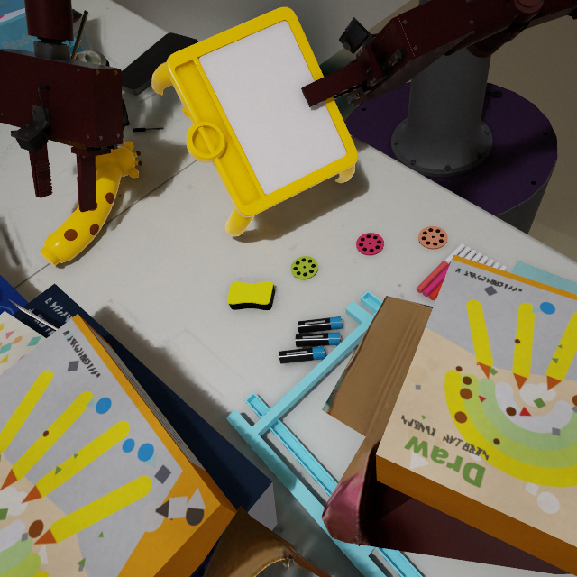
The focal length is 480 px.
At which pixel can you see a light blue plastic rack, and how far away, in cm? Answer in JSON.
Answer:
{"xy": [256, 440], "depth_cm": 45.6}

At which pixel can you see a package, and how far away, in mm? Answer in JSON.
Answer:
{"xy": [395, 514], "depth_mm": 373}

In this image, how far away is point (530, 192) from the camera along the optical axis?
112.0 cm

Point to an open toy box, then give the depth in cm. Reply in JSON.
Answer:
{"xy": [505, 389], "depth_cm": 35.0}

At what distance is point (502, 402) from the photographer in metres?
0.345

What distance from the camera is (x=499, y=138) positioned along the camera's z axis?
1232mm

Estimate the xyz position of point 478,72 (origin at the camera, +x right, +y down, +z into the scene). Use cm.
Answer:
(40.3, -45.9, 101.8)

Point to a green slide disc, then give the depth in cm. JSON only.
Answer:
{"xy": [299, 264], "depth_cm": 58.7}

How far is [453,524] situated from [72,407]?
11.73 inches

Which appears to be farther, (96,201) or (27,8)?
(96,201)

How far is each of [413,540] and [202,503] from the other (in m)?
0.168

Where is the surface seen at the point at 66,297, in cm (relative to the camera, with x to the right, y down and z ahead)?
(-22.7, 1.0, 48.9)

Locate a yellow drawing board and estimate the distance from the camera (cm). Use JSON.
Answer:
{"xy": [272, 124], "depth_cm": 52.8}

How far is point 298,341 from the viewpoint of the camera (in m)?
0.517

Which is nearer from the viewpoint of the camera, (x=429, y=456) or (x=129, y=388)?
(x=429, y=456)

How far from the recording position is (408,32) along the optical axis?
474mm

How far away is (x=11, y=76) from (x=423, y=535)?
635 mm

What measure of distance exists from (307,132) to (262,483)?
37.0cm

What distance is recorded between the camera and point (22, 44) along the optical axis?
0.731 metres

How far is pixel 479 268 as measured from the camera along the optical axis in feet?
1.333

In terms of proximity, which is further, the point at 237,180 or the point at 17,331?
the point at 237,180

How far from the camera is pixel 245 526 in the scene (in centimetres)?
31.6
